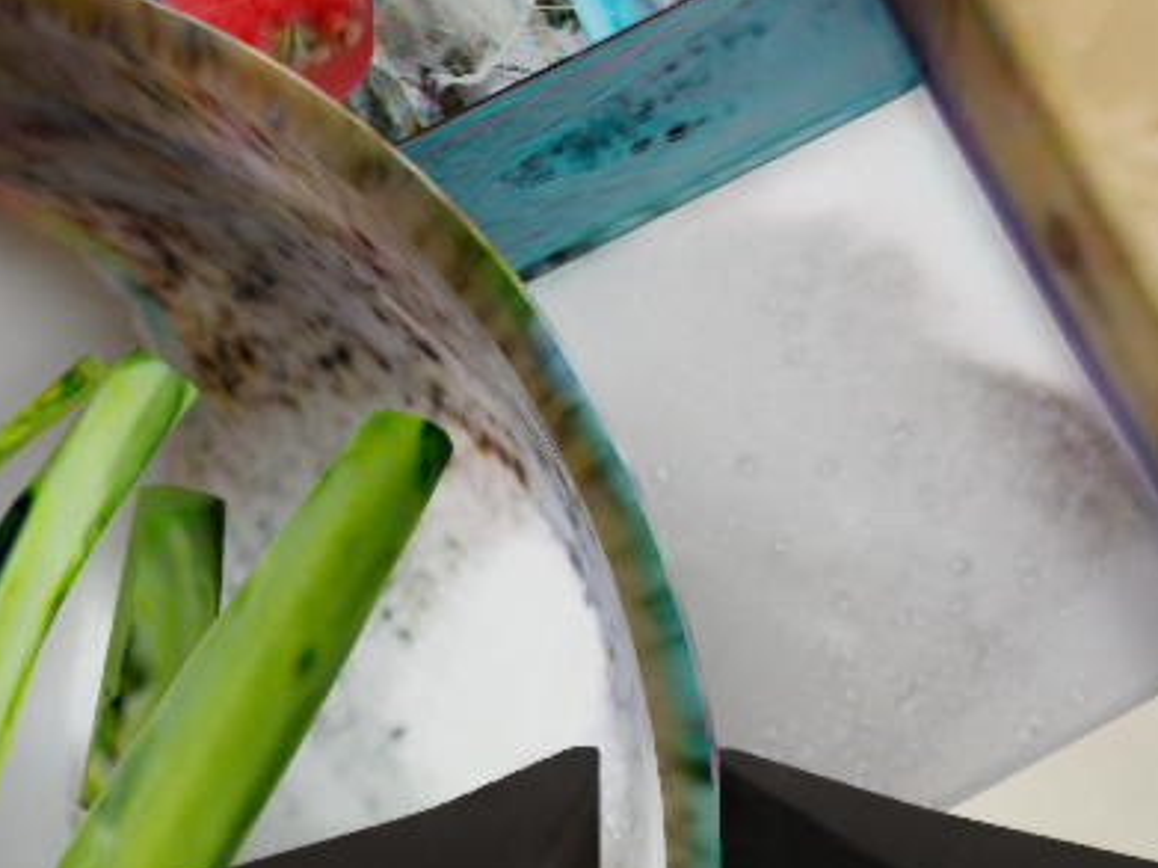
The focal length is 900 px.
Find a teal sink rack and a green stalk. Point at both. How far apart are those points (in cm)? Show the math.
Teal sink rack: at (549, 146), depth ≈ 15.5 cm
Green stalk: at (300, 635), depth ≈ 9.9 cm
Offset in the image plane ≈ 8.3 cm
Depth offset = 15.5 - 9.9 = 5.6 cm
Total distance = sqrt(offset in the image plane^2 + depth offset^2) = sqrt(8.3^2 + 5.6^2) = 10.0 cm
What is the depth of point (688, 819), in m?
0.064
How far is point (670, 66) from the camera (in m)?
0.156
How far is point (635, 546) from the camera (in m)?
0.067
